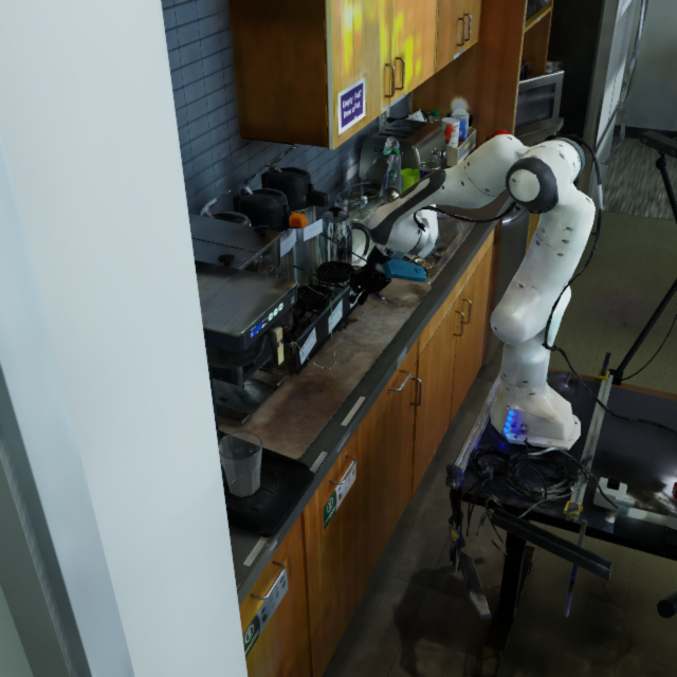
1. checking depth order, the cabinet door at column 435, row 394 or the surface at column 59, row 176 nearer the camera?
the surface at column 59, row 176
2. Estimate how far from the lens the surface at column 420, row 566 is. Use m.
2.65 m
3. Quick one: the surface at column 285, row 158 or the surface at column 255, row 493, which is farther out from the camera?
the surface at column 285, row 158
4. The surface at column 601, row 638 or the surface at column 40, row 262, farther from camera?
the surface at column 601, row 638
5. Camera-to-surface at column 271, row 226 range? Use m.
2.13 m
